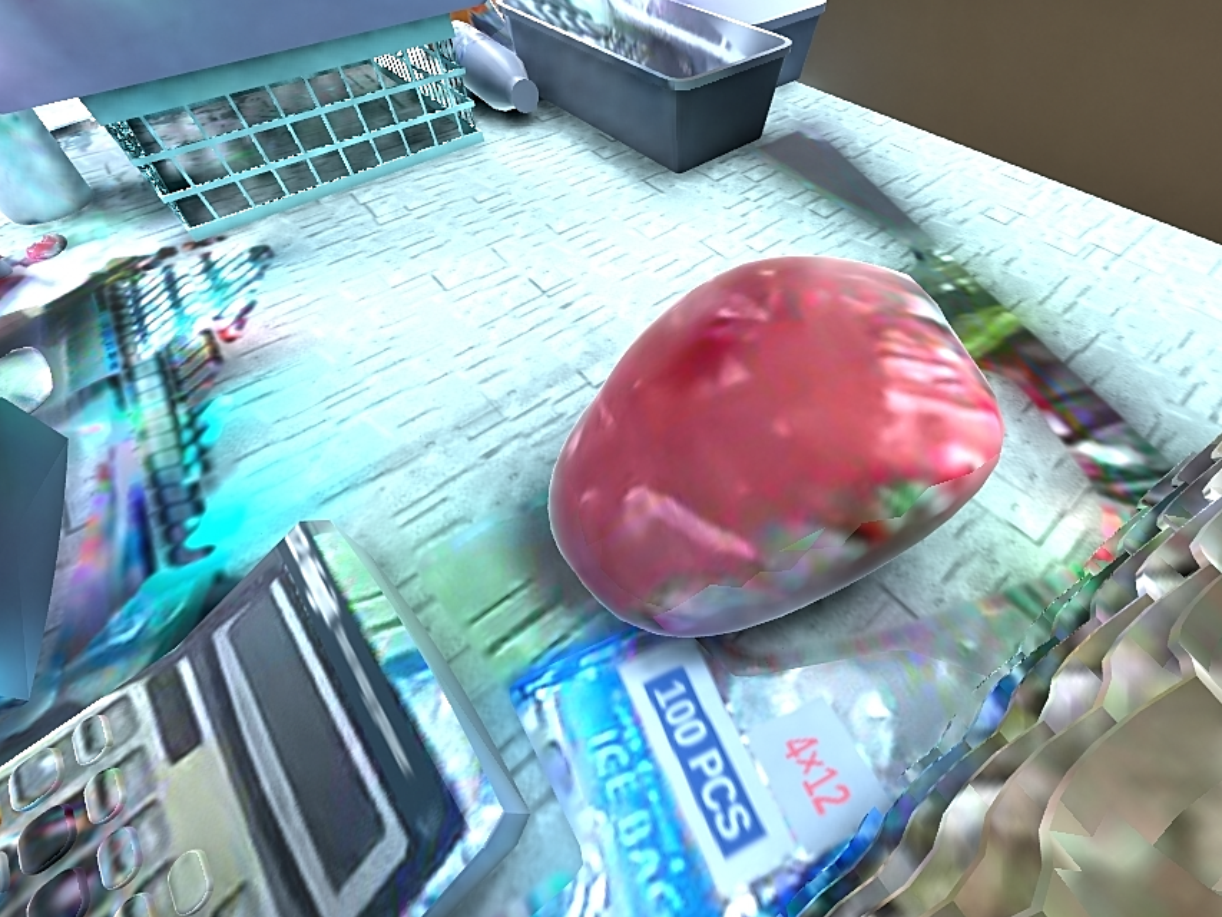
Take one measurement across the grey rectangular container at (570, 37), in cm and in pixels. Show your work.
Real span ≈ 26.6 cm
Edge pixels: (508, 30), (767, 117)
Apparent span = √((767 − 508)² + (117 − 30)²) = 273 px
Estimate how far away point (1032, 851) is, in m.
0.103
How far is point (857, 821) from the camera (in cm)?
17.3
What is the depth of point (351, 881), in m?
0.148
